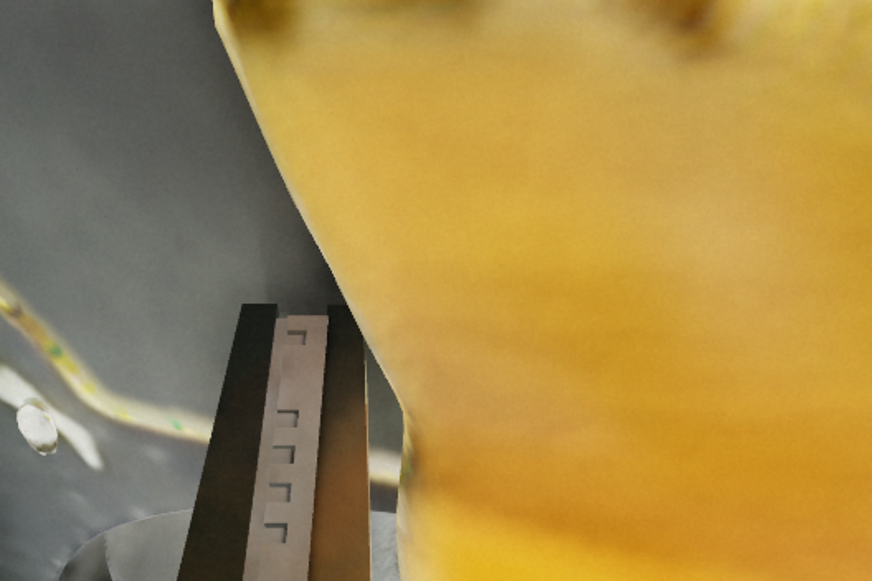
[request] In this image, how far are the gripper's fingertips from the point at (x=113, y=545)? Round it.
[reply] Around 0.14 m
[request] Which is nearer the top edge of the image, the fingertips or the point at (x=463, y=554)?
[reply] The fingertips
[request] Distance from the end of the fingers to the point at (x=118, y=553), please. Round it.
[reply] Around 0.14 m
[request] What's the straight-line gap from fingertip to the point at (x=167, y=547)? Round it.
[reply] Around 0.16 m
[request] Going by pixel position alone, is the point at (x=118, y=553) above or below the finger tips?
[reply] Below
